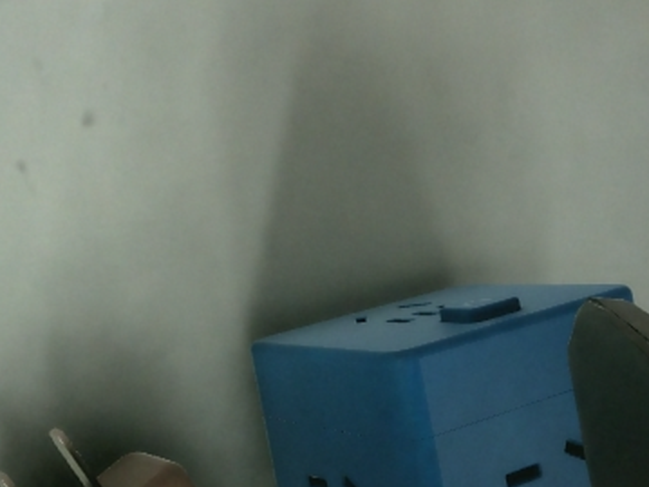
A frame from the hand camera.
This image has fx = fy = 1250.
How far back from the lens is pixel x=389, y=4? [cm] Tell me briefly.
Pixel x=389, y=4 appears at a camera distance of 29.0 cm.
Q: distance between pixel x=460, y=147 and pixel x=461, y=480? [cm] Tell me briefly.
Taking depth into account, pixel x=460, y=147 and pixel x=461, y=480 are 10.0 cm apart.
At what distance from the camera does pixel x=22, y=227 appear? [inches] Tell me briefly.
Seen from the camera, pixel x=22, y=227 lies at a depth of 9.6 in.
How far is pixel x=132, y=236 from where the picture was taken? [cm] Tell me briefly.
The camera is separated from pixel x=132, y=236 by 25.6 cm.
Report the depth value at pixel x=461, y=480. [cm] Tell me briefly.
Pixel x=461, y=480 appears at a camera distance of 22.2 cm.
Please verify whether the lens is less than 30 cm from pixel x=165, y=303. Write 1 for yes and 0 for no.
1
